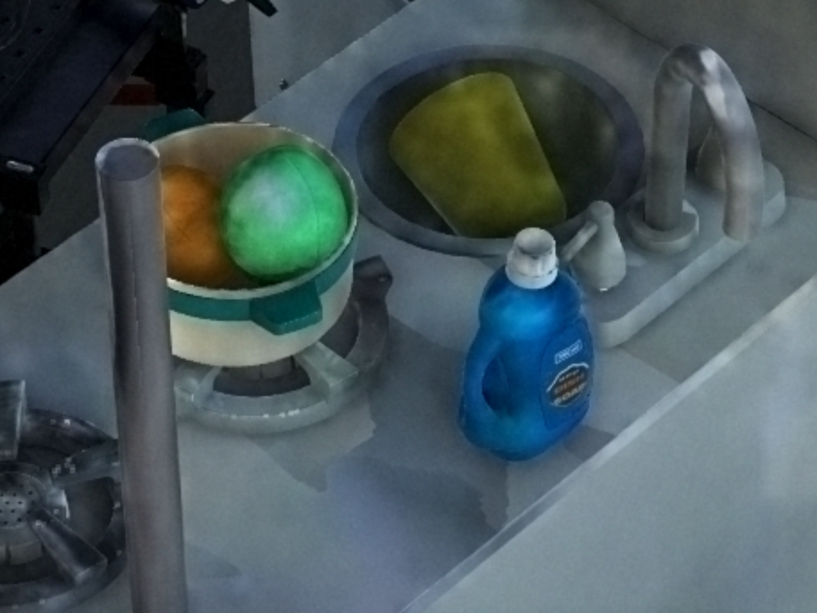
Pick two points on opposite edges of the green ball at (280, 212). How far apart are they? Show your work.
True span ~ 6.2 cm
Edges: (224, 241), (338, 184)
Apparent span = sqrt((338 - 224)**2 + (241 - 184)**2) = 127 px
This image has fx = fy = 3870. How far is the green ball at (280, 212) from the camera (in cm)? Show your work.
Distance = focal length * true span / apparent span = 3870 * 6.2 / 127 = 188.9 cm
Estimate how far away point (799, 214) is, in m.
2.040
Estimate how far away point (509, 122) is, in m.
2.070
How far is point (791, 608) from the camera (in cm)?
219.6
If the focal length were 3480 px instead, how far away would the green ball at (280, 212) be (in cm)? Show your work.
Distance = focal length * true span / apparent span = 3480 * 6.2 / 127 = 169.9 cm
